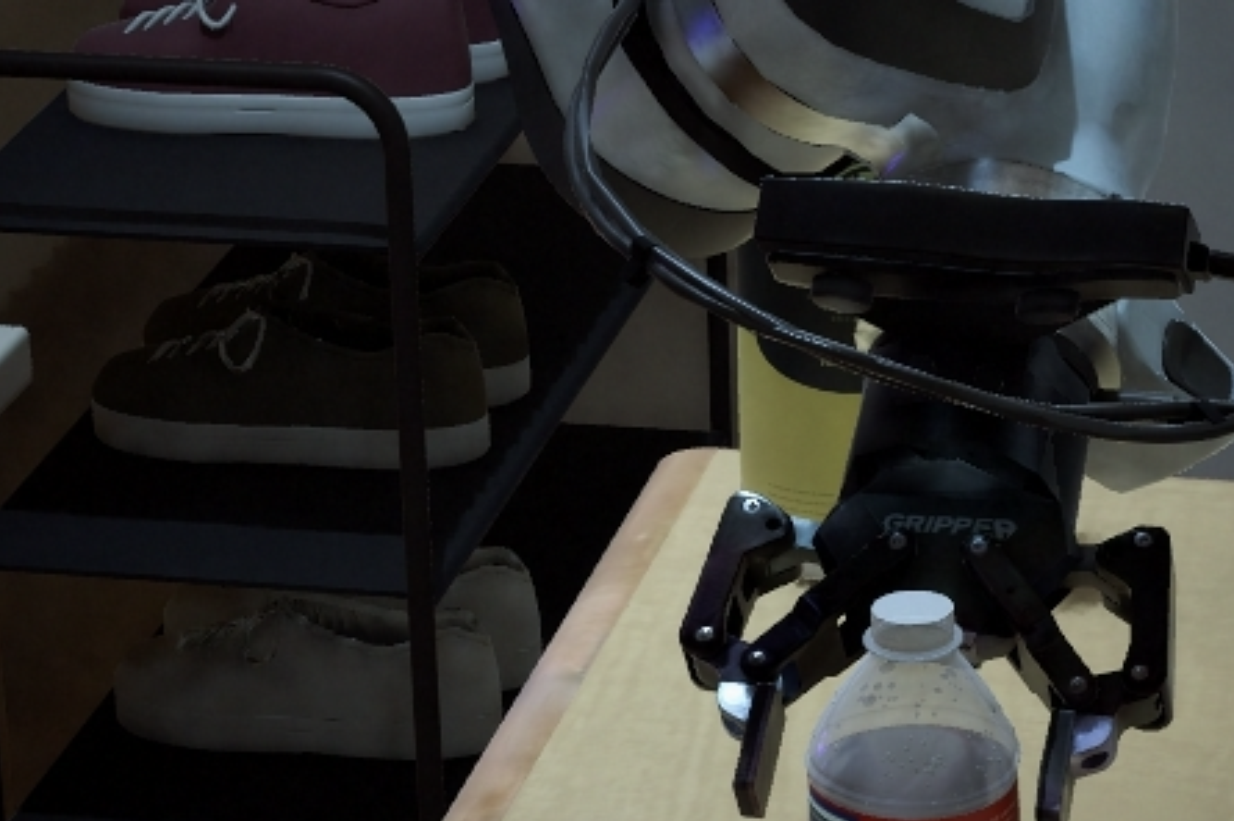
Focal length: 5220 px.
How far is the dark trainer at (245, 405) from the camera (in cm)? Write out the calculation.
Real span ≈ 9.6 cm
Opposite edges: (244, 462), (249, 308)
Span in pixels = √((249 - 244)² + (462 - 308)²) = 154 px
Distance from the camera = focal length · real span / span in pixels = 5220 · 9.6 / 154 = 325.4 cm
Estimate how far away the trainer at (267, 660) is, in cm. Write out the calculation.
Real span ≈ 10.0 cm
Opposite edges: (263, 751), (270, 596)
Span in pixels = √((270 - 263)² + (751 - 596)²) = 155 px
Distance from the camera = focal length · real span / span in pixels = 5220 · 10.0 / 155 = 336.8 cm
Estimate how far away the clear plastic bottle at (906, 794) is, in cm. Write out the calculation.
Real span ≈ 6.3 cm
Opposite edges: (806, 794), (1017, 794)
Span in pixels = 1017 - 806 = 211 px
Distance from the camera = focal length · real span / span in pixels = 5220 · 6.3 / 211 = 155.9 cm
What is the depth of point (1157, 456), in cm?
169.8
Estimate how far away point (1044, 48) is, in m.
1.666
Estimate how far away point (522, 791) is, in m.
1.899
